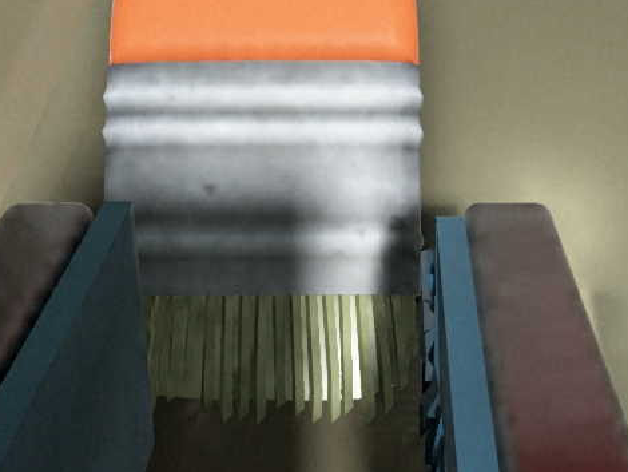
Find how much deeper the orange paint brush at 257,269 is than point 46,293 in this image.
About 5.4 centimeters.
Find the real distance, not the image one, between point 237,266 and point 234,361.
It comes to 1.0 centimeters.
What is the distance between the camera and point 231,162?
It's roughly 13.0 centimeters from the lens.
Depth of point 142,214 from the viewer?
The camera is 13.1 centimeters from point 142,214.
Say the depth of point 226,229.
The camera is 13.0 centimeters from point 226,229.
